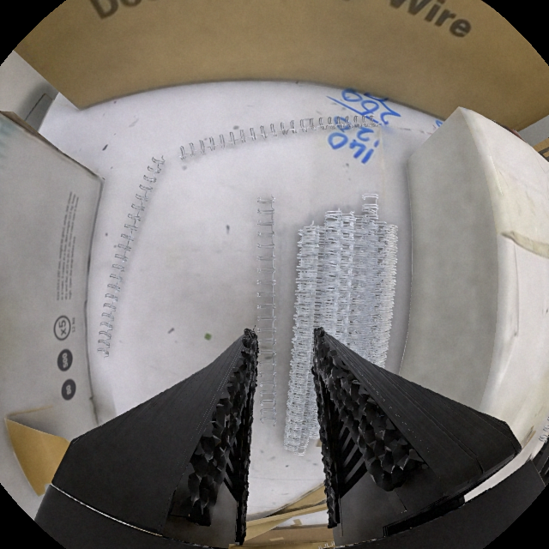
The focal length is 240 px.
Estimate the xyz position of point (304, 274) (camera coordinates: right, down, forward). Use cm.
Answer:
(2.0, 0.0, 16.4)

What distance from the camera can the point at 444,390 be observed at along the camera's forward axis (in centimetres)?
10.7

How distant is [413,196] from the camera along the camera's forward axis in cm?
16.7

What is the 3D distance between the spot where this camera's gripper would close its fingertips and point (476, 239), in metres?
0.116

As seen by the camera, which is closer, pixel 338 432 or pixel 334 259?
pixel 338 432

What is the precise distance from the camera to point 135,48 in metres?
0.108

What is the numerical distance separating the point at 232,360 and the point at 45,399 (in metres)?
0.180

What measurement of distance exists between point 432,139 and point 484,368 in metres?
0.155

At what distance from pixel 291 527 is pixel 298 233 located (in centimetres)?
32.6

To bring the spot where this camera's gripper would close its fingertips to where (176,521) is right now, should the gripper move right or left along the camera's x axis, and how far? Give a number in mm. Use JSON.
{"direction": "left", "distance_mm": 15}

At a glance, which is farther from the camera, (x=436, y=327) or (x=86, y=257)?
(x=86, y=257)

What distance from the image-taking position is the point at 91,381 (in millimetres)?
163

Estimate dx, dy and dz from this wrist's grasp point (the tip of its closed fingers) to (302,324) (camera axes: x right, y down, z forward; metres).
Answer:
(0.015, 0.007, 0.069)

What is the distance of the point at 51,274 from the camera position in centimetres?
11.9

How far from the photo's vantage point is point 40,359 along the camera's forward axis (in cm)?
10.3

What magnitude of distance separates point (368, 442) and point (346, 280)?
138 millimetres

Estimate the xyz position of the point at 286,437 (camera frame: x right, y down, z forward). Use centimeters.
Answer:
(0.9, 13.1, 16.0)

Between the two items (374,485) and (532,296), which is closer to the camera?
(374,485)

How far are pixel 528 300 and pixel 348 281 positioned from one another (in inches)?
4.77

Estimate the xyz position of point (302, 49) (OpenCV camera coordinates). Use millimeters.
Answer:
(22, -180, 128)

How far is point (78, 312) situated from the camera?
152 millimetres

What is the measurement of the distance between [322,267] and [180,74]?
0.219 m

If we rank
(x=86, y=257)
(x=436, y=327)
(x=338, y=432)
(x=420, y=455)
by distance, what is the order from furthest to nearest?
1. (x=86, y=257)
2. (x=436, y=327)
3. (x=338, y=432)
4. (x=420, y=455)

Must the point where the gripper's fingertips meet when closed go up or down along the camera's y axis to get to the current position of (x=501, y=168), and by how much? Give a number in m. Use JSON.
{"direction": "up", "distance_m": 0.087}

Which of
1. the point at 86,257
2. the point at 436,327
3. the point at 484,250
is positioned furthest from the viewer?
the point at 86,257

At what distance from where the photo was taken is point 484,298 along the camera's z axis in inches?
3.47

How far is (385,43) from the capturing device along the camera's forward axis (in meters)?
0.104
